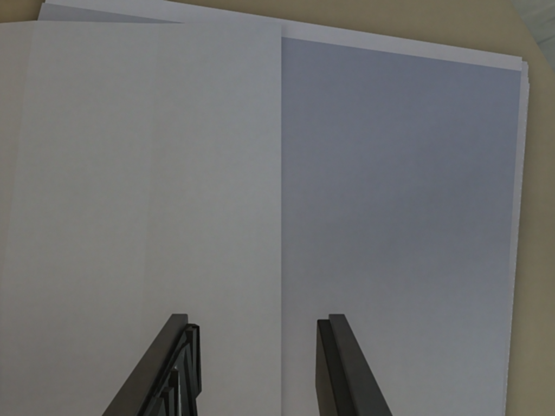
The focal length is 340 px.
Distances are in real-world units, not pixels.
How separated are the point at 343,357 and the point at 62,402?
0.113m

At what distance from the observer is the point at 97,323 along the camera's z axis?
0.126 metres

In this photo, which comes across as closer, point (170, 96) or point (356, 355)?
point (356, 355)

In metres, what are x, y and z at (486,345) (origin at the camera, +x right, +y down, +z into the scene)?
(0.079, 0.052, 0.129)

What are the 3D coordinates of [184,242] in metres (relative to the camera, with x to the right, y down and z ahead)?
(-0.036, 0.013, 0.132)

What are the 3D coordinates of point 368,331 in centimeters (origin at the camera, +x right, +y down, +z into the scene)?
(3.4, 4.7, 12.9)

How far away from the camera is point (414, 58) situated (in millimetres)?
146

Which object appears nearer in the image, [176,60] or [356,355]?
[356,355]

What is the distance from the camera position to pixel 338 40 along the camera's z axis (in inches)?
5.81

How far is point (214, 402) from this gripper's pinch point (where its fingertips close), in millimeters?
54

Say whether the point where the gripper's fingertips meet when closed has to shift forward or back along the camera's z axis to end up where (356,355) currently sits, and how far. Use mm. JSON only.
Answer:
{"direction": "back", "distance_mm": 17}

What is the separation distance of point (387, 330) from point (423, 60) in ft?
0.371

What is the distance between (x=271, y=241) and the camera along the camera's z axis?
132 millimetres

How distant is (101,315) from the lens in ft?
0.417

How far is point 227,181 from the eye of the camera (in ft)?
0.444

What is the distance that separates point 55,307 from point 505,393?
0.174 meters

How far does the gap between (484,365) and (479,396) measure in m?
0.011

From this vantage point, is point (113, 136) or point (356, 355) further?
point (113, 136)

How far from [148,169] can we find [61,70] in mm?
56

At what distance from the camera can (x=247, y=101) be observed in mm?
140

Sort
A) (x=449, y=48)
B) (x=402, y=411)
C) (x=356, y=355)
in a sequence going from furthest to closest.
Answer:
1. (x=449, y=48)
2. (x=402, y=411)
3. (x=356, y=355)

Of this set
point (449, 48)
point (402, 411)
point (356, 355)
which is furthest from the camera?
point (449, 48)

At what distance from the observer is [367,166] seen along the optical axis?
13.8 cm

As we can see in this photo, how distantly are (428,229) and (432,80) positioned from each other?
0.063 metres

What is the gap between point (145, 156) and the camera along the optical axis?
0.449 feet

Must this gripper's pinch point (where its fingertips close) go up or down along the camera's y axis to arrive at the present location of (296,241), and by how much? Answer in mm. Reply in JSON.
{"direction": "up", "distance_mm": 23}

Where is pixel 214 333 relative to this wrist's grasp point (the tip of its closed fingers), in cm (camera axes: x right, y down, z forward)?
(-1.9, 1.1, 4.2)
